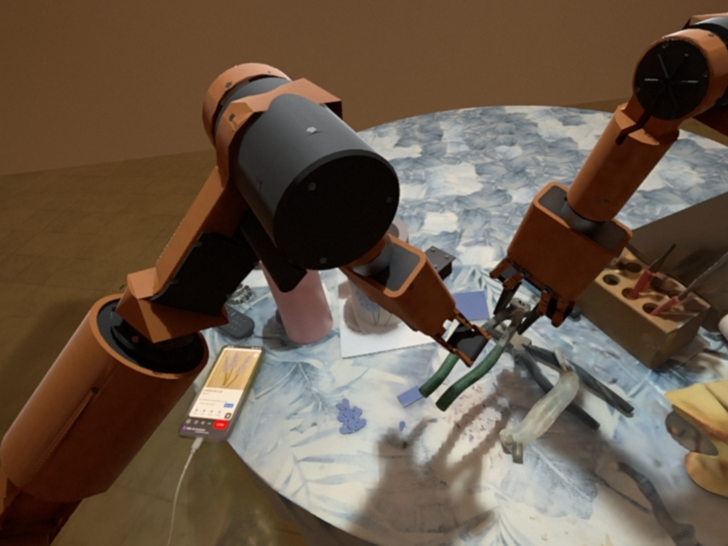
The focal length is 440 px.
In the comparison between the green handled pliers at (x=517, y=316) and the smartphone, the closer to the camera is the green handled pliers.
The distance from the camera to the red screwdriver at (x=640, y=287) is 610 mm.
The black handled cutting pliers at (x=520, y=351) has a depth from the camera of 634 mm.
